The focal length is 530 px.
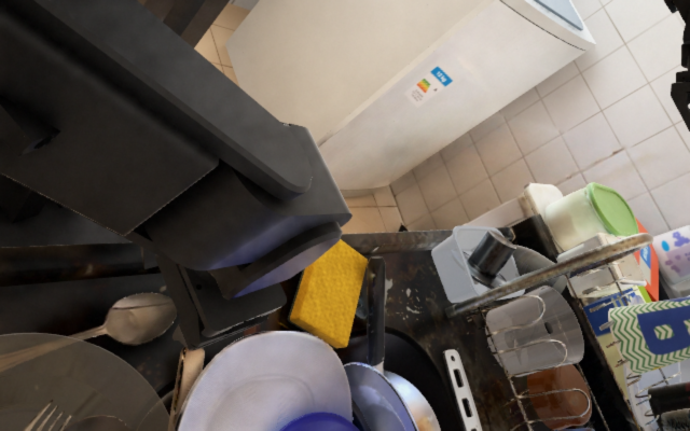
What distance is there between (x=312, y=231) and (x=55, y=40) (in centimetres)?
15.2

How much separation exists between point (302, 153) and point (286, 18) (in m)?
1.664

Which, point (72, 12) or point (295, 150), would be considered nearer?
point (72, 12)

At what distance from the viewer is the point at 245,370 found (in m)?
0.503

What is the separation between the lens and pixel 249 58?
75.82 inches

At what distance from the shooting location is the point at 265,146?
23.0cm

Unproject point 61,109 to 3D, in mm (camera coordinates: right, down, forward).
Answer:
(-97, -37, 181)

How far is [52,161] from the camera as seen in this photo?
7.76 inches

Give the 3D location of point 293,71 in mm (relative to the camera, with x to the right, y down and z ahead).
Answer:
(-172, -482, 1764)

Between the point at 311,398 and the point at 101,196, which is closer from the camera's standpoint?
the point at 101,196

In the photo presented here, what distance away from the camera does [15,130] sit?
0.176 meters

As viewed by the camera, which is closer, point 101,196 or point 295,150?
point 101,196

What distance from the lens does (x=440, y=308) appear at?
0.764 meters

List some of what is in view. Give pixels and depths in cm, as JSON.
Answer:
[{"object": "table spoon", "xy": [126, 328], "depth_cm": 44.7}, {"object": "dish drying rack", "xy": [574, 264], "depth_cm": 67.8}]

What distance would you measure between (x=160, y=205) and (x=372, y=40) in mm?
1412

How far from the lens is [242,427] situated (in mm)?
502

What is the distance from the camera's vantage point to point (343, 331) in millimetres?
585

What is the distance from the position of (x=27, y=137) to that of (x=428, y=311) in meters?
0.630
